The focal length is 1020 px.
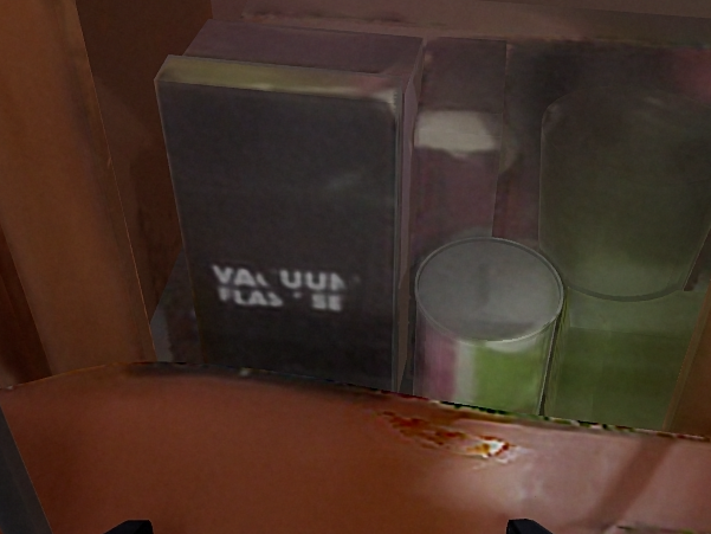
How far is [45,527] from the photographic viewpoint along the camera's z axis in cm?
31.3

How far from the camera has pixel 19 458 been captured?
0.290 m

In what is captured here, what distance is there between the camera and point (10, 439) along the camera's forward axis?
0.927ft

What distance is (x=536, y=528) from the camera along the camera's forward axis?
10.5 centimetres

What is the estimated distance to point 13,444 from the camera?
285mm

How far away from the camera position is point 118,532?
4.09 inches

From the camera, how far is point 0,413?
10.83 inches

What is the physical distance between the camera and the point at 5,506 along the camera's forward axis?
29.1 cm
